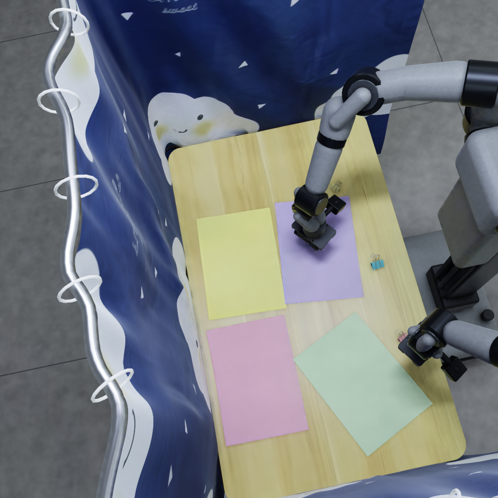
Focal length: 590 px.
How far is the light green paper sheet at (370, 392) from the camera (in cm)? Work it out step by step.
True size ≈ 29.6 cm
Opposite edges: (324, 335), (400, 430)
Apparent size = sqrt((400 - 324)^2 + (430 - 335)^2) = 122 px
Depth = focal length * true size / apparent size = 590 * 29.6 / 122 = 143.1 cm
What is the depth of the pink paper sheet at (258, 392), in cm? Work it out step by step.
True size ≈ 29.9 cm
Opposite edges: (244, 322), (267, 438)
Apparent size = sqrt((267 - 244)^2 + (438 - 322)^2) = 118 px
Depth = focal length * true size / apparent size = 590 * 29.9 / 118 = 149.5 cm
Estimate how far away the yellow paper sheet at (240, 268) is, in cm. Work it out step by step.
True size ≈ 29.4 cm
Opposite edges: (232, 213), (247, 313)
Apparent size = sqrt((247 - 232)^2 + (313 - 213)^2) = 101 px
Depth = focal length * true size / apparent size = 590 * 29.4 / 101 = 171.7 cm
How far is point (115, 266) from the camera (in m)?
0.851
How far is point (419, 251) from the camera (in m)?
2.176
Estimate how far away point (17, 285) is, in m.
2.439
